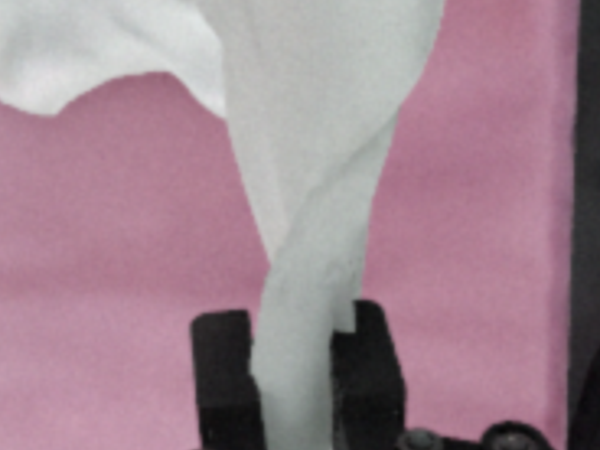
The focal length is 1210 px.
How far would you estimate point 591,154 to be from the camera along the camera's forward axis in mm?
1268

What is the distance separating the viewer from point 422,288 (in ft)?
1.711

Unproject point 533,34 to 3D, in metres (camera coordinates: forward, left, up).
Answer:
(0.451, -0.083, 0.068)

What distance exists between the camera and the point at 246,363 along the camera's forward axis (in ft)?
0.486

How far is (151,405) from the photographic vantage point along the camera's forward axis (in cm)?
57.5

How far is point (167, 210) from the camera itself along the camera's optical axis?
1.672 feet

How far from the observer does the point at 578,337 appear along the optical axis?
1.401 m

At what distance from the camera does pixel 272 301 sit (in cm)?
14.8

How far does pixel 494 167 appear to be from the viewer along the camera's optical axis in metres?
0.485

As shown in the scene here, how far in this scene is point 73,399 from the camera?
57.7 centimetres

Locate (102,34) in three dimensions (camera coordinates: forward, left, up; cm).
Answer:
(42.2, 6.9, 6.6)
